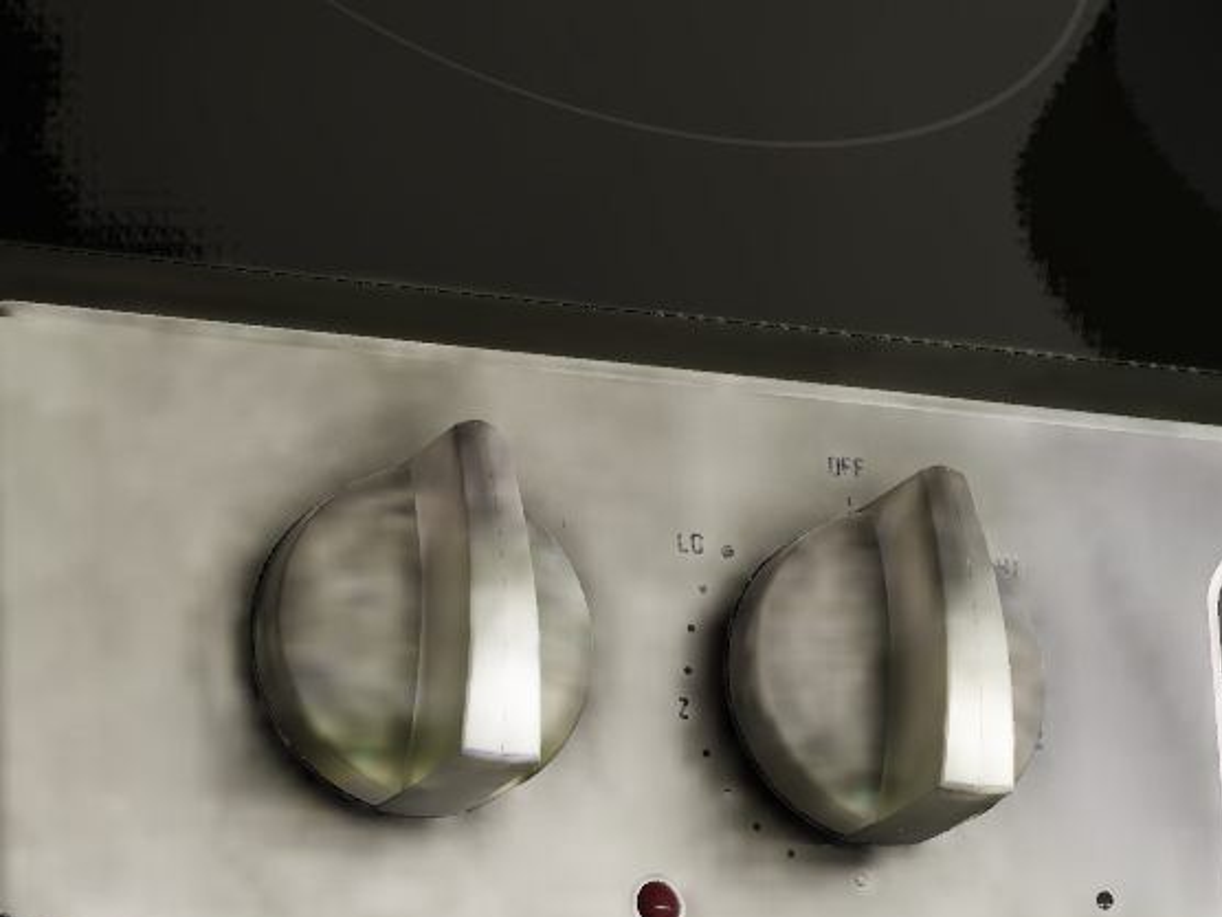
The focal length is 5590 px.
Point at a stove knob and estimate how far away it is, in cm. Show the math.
Pixel: (930, 680)
Edge pixels: (819, 527), (954, 826)
Size in pixels = sqrt((954 - 819)^2 + (826 - 527)^2) = 328 px
Actual size: about 5.1 cm
Depth = focal length * actual size / size in pixels = 5590 * 5.1 / 328 = 86.9 cm
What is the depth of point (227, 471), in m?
0.834
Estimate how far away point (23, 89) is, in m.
0.867
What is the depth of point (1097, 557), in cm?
90.6
